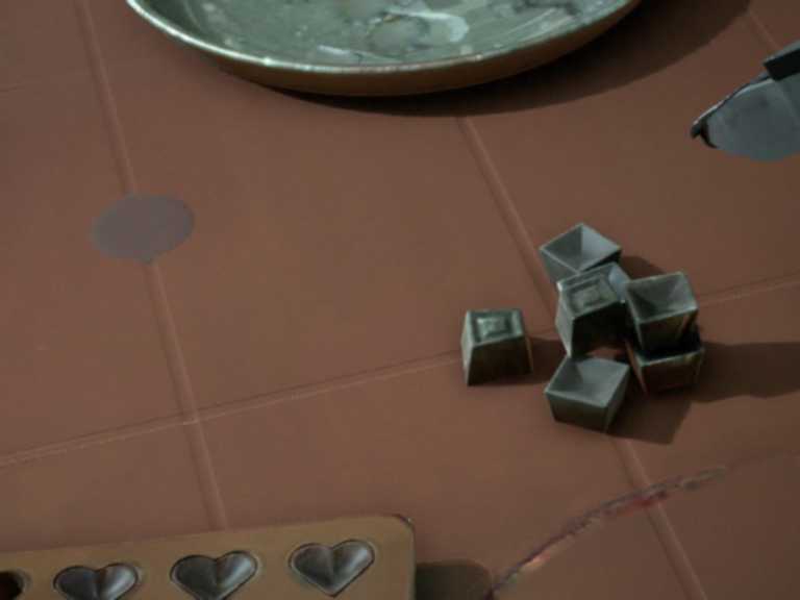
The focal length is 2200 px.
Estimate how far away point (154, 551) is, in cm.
74.9
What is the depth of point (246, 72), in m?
0.99
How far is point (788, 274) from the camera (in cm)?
86.7
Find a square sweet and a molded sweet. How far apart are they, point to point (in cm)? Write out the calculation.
Square sweet: pixel (650, 316), depth ≈ 81.0 cm
Molded sweet: pixel (573, 260), depth ≈ 86.5 cm
Difference in the image plane ≈ 3.2 cm
Depth difference = 86.5 − 81.0 = 5.5 cm
Distance = √(difference in the image plane² + depth difference²) = √(3.2² + 5.5²) = 6.4 cm
